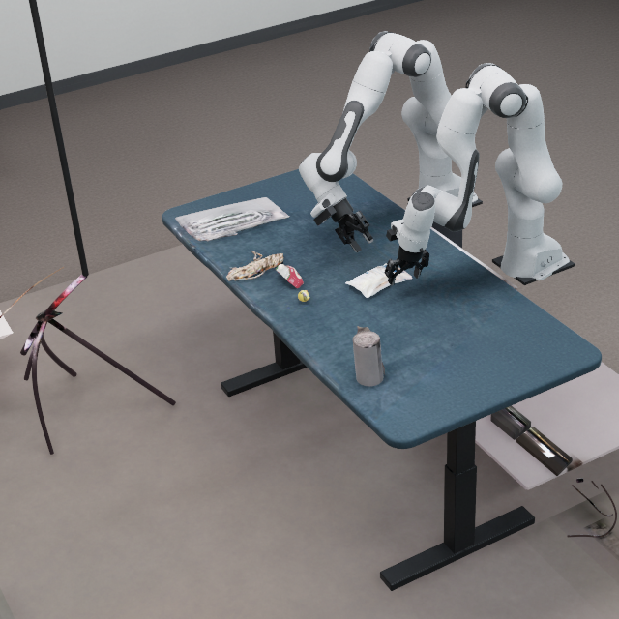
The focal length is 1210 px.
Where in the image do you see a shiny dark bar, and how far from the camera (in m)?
(558, 457), 3.937 m

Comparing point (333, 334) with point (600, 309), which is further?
point (600, 309)

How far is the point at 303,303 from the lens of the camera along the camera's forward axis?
3791 mm

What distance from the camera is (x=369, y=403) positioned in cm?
335.7

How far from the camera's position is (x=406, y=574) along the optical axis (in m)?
3.78

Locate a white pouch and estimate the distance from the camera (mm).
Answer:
(369, 286), 3783 mm

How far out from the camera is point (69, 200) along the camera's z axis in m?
4.00

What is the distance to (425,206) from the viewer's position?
3533mm

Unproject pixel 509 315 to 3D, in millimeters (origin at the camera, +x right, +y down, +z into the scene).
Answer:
(608, 19, 3673)

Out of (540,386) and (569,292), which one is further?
(569,292)

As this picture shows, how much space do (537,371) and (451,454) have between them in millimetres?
398

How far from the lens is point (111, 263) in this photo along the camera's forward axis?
5.48 meters

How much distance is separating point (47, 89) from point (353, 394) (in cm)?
137.4

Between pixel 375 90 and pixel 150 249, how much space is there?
81.53 inches

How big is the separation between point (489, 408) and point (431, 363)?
0.837ft

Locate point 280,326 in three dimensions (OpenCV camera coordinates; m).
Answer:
(-0.087, 0.052, 3.693)

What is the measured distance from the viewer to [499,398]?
3.34m

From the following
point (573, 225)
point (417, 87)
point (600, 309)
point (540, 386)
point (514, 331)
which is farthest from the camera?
point (573, 225)

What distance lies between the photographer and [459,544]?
12.556 ft

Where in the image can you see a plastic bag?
[217,228]
